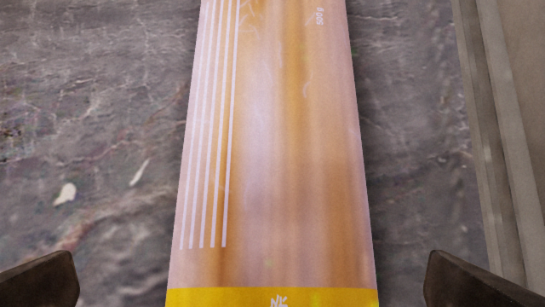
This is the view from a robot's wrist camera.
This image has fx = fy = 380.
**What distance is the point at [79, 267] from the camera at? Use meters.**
0.160 meters

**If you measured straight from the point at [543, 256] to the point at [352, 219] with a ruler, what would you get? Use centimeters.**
12.2 centimeters

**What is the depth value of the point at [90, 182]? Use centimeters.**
17.6 centimeters

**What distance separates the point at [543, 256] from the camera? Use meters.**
0.193 meters

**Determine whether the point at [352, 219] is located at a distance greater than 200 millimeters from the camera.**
No

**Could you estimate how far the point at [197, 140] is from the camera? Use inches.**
6.2 inches

